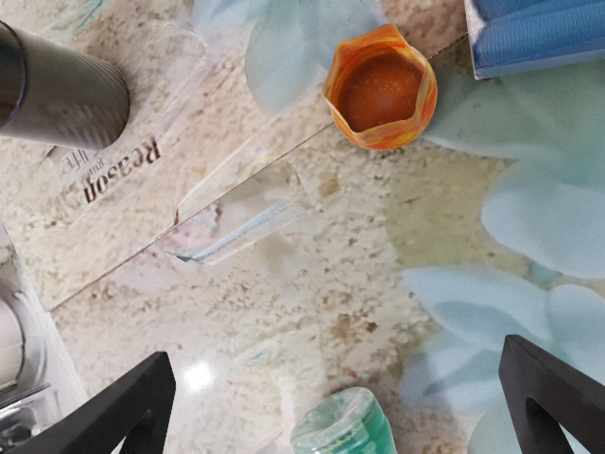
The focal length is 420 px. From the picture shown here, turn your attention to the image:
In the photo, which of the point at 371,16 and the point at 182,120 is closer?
the point at 371,16

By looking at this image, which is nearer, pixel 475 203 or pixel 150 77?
pixel 475 203

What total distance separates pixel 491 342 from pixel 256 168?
0.680ft

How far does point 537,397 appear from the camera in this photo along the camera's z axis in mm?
91

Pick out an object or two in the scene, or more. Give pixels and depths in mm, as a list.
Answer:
- orange cup (368, 87): 292 mm

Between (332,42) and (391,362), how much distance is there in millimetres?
234

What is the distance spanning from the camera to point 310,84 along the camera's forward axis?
1.010 ft

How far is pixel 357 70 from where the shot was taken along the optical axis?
293 millimetres

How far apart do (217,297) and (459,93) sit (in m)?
0.235

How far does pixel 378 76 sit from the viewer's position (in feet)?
0.949

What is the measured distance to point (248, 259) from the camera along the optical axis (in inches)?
13.03

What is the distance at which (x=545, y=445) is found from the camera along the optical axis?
92mm

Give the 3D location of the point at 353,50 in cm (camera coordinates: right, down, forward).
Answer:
(3.2, -11.3, 26.8)

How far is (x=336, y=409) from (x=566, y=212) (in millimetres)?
199

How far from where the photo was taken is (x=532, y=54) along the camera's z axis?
0.222 metres

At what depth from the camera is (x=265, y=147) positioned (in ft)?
1.055

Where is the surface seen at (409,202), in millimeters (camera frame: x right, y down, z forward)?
(74, -17, 290)
